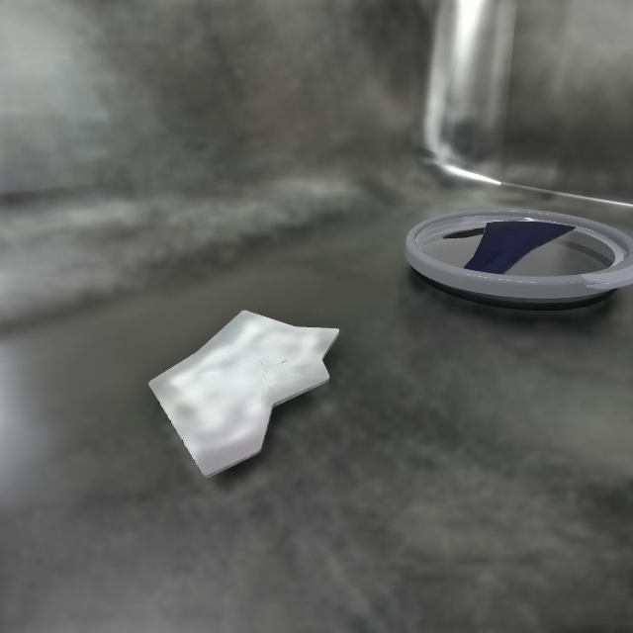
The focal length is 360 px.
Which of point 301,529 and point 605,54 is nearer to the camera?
point 301,529

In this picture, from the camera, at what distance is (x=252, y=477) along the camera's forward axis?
0.250ft

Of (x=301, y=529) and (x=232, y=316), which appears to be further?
(x=232, y=316)

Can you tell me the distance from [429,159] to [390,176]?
41mm

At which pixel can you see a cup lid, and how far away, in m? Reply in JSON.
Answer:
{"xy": [525, 257], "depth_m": 0.150}

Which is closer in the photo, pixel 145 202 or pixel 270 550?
pixel 270 550

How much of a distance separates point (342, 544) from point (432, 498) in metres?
0.02

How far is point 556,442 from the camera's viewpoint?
81 millimetres

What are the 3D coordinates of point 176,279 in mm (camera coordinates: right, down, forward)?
(-64, -17, 164)

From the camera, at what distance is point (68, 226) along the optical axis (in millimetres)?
152

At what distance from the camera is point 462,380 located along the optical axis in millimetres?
101

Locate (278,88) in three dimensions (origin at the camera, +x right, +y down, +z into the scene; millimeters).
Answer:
(-20, -122, 193)

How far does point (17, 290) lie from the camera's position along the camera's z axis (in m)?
0.14

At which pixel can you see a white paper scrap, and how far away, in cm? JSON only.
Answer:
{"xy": [200, 397], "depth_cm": 9.3}

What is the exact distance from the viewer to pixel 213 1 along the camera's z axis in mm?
163

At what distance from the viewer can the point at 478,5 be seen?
0.793 ft

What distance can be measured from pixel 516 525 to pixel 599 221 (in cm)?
21.0

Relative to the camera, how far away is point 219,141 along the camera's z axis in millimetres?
182

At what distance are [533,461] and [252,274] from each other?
5.16 inches
